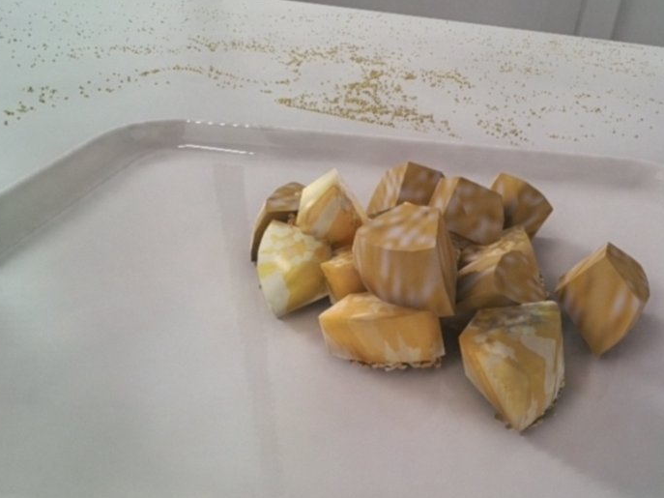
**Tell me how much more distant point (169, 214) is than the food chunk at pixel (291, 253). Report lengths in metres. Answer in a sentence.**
How much farther point (169, 214) is than the food chunk at pixel (291, 253) from the camera: 0.044 m.

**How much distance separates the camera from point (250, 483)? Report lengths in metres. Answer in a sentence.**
The range from the camera to point (250, 483) is 0.097 m.

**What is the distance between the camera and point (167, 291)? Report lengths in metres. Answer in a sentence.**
Point (167, 291) is at a depth of 0.149 m.

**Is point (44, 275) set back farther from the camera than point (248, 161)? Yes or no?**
no

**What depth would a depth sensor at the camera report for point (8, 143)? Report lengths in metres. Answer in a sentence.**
In camera coordinates, point (8, 143) has a depth of 0.251 m.

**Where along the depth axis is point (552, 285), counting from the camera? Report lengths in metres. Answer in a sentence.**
The distance between the lens and point (552, 285) is 0.148 m.

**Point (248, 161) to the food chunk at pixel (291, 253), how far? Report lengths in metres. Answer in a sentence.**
Between point (248, 161) and the food chunk at pixel (291, 253), the distance is 0.097 m.

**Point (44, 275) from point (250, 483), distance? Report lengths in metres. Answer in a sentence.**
As the crow flies, point (44, 275) to point (250, 483) is 0.098 m.

